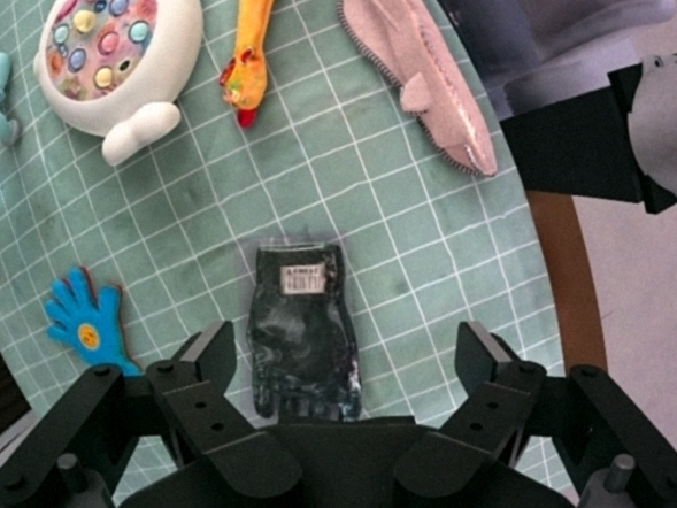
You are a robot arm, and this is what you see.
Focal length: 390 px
<question>Not the pixel distance, the real one: how far is the spot at (593, 382) from the blue hand clapper @ (94, 330)?</question>
<answer>around 18.0 in</answer>
<question>Let me know the depth of the blue hand clapper @ (94, 330).</question>
<answer>around 15.0 in</answer>
<question>Taking depth into account, what's the distance between the spot at (461, 344) and the spot at (646, 6)?</question>
<answer>around 22.5 in</answer>
<question>Is the spot at (471, 390) or the spot at (646, 6) the nearer one?</question>
<answer>the spot at (471, 390)</answer>
<question>Tell me the distance from the viewpoint to the spot at (463, 336).</question>
<answer>around 5.3 in</answer>
